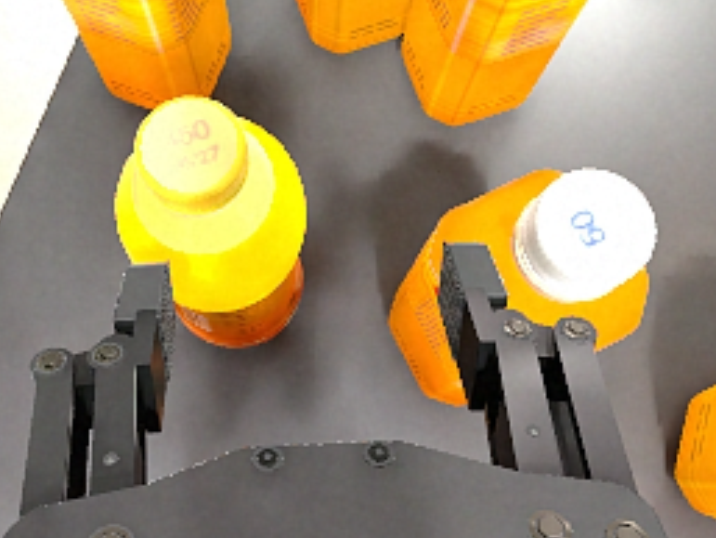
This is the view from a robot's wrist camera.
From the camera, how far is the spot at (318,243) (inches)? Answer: That's 17.3 inches.
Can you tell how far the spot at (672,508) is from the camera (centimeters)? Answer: Approximately 42.5 centimeters.
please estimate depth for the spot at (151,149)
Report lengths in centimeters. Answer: 22.8 centimeters, roughly.
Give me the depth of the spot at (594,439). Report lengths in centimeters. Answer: 13.7 centimeters.
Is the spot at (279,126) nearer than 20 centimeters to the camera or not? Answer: no
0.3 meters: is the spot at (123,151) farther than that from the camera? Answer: yes
